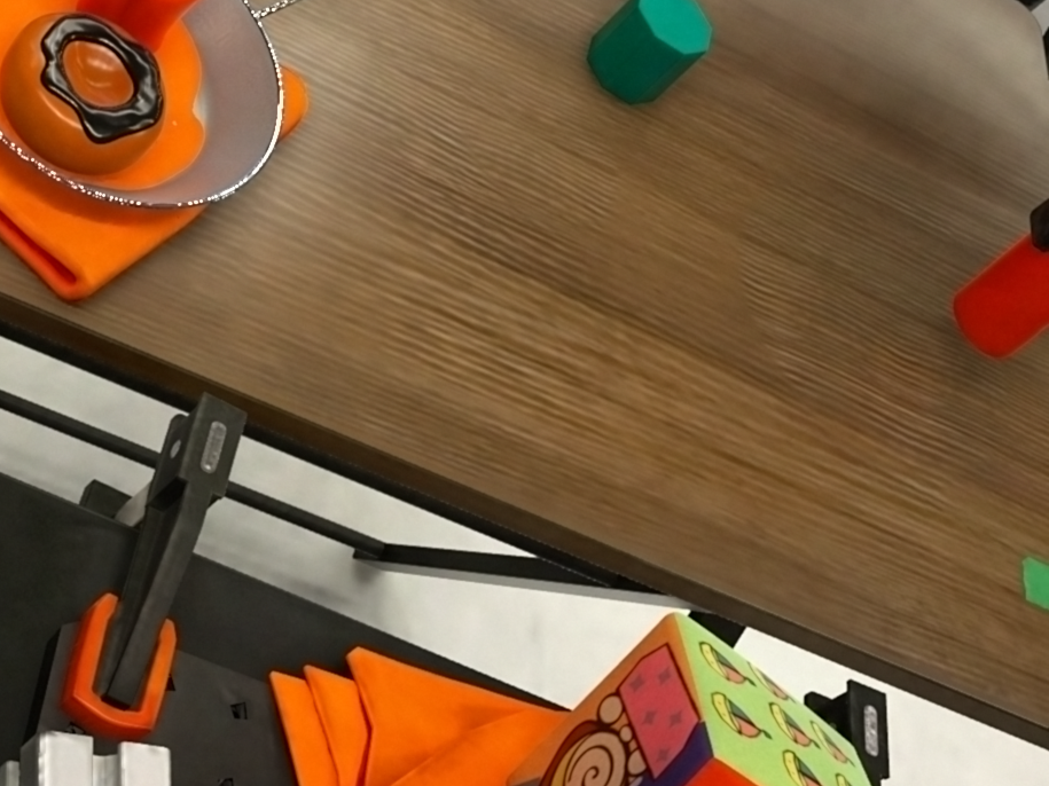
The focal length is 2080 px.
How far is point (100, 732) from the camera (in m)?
0.61
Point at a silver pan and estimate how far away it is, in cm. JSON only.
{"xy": [229, 100], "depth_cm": 77.2}
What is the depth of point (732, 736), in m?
0.59
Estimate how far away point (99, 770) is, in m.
0.57
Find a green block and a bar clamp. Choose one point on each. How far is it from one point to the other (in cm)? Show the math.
Green block: pixel (637, 40), depth ≈ 90.0 cm
Bar clamp: pixel (118, 671), depth ≈ 60.7 cm
Offset across the image ≈ 28.6 cm
Depth offset = 90.0 - 60.7 = 29.3 cm
Straight-line distance = √(offset across the image² + depth offset²) = √(28.6² + 29.3²) = 40.9 cm
